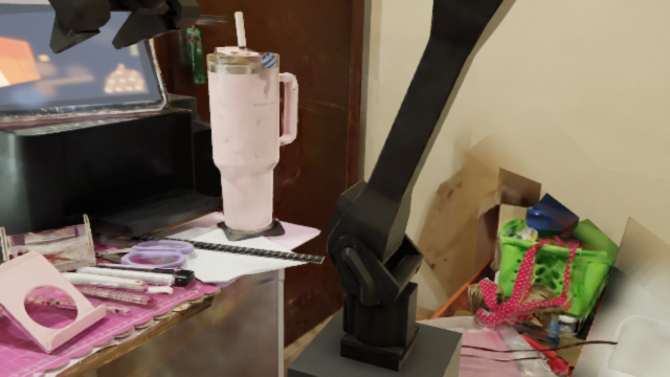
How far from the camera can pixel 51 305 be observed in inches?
26.97

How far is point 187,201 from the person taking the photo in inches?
36.09

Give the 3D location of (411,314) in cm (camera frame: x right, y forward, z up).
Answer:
(7.6, 59.2, -12.4)

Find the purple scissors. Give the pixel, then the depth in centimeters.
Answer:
[139,250], 80.7 centimeters

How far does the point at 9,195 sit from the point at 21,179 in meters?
0.045

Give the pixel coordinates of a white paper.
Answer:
[226, 267]

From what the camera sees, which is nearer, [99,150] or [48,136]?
[48,136]

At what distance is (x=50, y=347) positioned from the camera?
1.922 ft

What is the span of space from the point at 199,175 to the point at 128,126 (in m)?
0.190

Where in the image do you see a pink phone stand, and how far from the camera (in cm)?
(16, 276), 62.7 cm

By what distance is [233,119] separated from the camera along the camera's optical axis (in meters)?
0.829

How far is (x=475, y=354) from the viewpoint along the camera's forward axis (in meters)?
1.241

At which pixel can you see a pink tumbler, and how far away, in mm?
[231, 83], 815 mm

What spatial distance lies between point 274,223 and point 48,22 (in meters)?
0.439

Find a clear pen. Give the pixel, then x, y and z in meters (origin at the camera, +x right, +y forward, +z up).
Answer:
[129,297], at (-0.234, 0.686, -0.124)

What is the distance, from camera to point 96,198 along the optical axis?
846 mm

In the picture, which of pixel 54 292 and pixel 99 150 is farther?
pixel 99 150

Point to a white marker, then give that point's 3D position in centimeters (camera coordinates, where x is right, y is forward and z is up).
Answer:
(82, 270), at (-31.2, 74.4, -10.1)

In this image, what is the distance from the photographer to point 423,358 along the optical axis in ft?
1.982

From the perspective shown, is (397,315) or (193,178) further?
(193,178)

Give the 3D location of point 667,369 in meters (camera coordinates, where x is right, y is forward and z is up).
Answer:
(0.575, 1.043, -0.313)

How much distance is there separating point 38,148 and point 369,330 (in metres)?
0.490

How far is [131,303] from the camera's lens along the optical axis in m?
0.695
